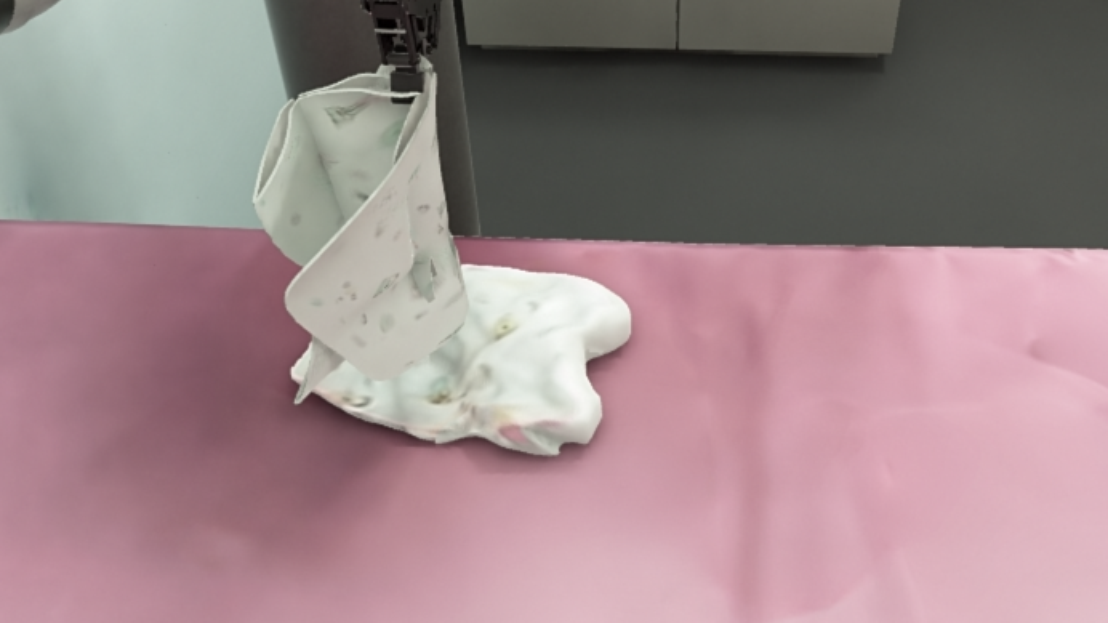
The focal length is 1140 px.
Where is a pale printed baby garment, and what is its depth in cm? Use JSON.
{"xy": [380, 314], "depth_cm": 67.8}
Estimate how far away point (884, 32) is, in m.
2.342
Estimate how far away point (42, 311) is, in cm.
84.9
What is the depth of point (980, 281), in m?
0.876
